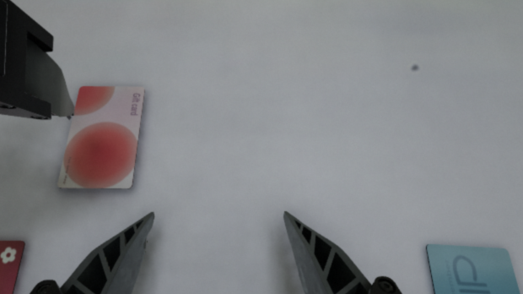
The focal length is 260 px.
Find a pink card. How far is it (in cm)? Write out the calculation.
Location: (98, 113)
Endpoints: (69, 133), (138, 142)
Size in pixels = sqrt((138 - 69)^2 + (142 - 133)^2) = 70 px
Physical size: about 5.5 cm
Depth = focal length * physical size / size in pixels = 260 * 5.5 / 70 = 20.4 cm
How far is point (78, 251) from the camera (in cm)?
17.4
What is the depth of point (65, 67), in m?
0.223
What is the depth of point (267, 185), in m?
0.188
